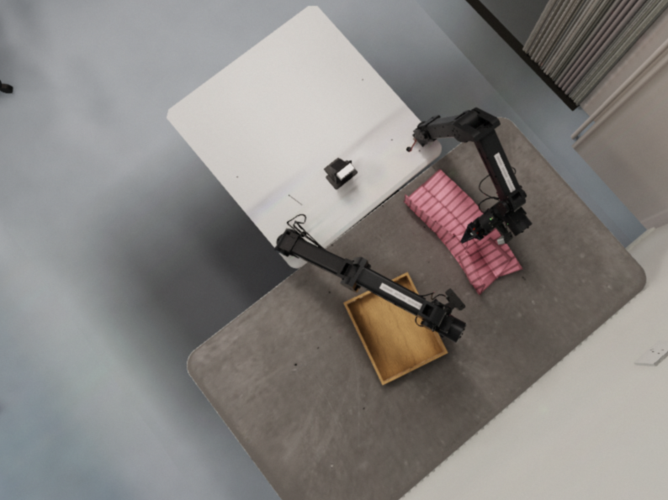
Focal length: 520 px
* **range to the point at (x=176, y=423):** 238 cm
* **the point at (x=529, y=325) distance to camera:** 165 cm
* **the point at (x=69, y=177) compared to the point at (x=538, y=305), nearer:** the point at (x=538, y=305)
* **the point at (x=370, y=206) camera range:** 175 cm
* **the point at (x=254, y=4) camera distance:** 276 cm
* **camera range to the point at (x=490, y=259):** 169 cm
